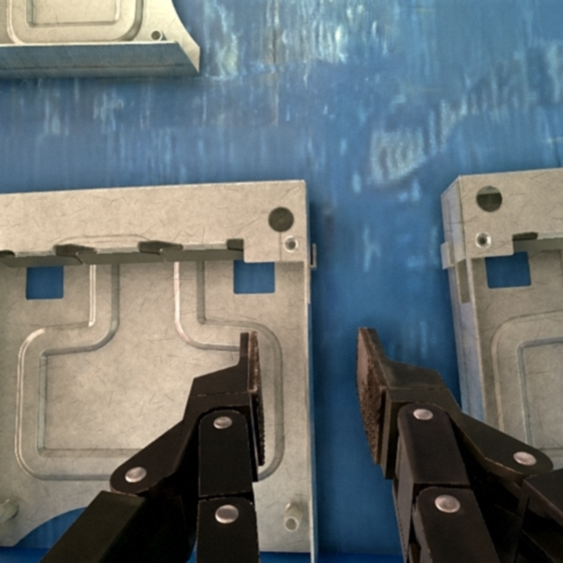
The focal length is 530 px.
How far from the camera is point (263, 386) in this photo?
0.571ft

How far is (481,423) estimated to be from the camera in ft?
0.372

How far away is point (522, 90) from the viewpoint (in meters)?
0.182

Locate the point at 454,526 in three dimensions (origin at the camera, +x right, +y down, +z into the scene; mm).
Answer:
(28, 40, 86)

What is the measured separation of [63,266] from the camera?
0.188 metres

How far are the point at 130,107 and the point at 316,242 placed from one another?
0.273ft

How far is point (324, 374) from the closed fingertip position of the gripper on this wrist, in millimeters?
14

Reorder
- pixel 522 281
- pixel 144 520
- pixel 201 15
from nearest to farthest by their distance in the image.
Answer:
pixel 144 520, pixel 522 281, pixel 201 15

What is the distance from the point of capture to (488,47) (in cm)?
18.4

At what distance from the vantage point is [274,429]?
0.172 meters

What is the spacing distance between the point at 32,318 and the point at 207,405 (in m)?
0.097

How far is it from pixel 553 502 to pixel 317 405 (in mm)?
91

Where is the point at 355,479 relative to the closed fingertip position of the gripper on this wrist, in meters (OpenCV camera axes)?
(0.016, 0.041, 0.006)

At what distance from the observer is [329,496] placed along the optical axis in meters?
0.172

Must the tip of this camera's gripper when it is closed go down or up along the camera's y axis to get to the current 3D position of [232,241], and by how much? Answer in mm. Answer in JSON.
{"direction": "up", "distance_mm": 37}

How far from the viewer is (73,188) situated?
0.190 m

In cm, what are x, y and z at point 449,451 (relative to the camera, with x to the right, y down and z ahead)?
(3.3, 3.3, 10.4)

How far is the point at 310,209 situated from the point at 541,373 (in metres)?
0.091

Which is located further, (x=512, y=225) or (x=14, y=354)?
(x=14, y=354)

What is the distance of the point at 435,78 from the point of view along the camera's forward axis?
0.184 m

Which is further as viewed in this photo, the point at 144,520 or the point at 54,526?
the point at 54,526

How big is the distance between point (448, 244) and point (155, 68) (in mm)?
116

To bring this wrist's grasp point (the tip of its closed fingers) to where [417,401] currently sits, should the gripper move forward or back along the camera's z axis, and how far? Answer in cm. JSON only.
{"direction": "back", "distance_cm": 4.4}

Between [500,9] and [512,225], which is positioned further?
[500,9]

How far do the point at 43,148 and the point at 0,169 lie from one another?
0.059 feet

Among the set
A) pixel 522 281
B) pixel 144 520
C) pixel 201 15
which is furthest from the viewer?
pixel 201 15

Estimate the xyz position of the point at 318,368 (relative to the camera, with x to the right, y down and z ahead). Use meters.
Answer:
(0.012, 0.029, 0.176)
